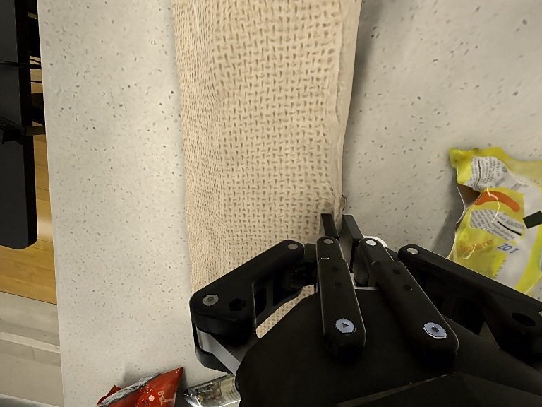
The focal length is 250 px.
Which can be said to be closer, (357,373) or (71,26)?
(357,373)

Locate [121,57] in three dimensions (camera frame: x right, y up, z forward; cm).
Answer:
(-13.0, 12.9, 22.6)

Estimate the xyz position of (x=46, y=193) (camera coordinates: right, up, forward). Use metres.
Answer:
(-1.082, 0.050, 1.271)

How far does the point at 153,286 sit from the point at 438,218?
0.33 metres

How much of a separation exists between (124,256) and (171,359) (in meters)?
0.16

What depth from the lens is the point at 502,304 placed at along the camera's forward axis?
0.08 metres

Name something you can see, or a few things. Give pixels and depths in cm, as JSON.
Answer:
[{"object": "yellow snack wrapper", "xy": [508, 243], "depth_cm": 17.5}]

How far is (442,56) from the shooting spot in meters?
0.20

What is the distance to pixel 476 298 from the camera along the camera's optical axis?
9.0 cm

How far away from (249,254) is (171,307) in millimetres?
179

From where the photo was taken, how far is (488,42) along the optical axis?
0.624 ft

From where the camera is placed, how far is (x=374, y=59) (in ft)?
0.67

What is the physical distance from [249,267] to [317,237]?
0.05 m

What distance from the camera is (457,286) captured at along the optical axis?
95 mm

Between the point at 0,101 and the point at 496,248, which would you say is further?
the point at 0,101

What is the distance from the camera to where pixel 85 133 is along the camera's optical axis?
25.3cm

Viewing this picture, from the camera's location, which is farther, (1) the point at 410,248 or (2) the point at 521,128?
(2) the point at 521,128

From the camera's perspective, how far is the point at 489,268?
0.584 ft
